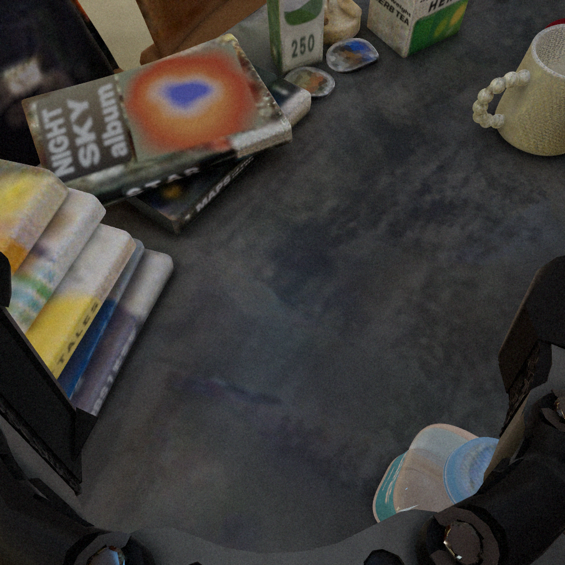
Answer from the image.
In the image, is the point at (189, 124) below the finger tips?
no
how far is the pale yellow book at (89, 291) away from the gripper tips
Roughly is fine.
0.26 metres
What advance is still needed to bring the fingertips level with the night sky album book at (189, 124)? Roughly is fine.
0.34 metres
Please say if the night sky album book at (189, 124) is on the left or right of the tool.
left
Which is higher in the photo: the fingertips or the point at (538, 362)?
the fingertips
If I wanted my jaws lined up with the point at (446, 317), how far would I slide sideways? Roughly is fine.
right 0.15 metres
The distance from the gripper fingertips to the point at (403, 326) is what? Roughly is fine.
0.29 metres
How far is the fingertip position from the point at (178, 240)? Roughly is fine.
0.33 metres
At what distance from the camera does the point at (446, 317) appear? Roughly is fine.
0.40 metres
